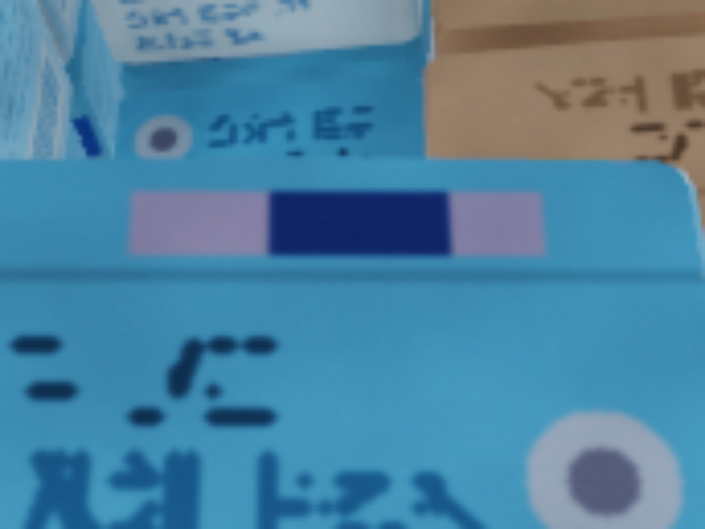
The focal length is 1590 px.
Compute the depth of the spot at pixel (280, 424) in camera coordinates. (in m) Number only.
0.098
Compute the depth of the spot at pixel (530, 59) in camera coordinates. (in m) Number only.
0.229
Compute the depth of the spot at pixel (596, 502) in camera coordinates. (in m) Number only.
0.097
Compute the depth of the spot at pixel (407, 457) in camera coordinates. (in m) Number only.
0.098
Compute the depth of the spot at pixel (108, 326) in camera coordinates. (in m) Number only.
0.101
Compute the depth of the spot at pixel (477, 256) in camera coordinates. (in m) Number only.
0.105
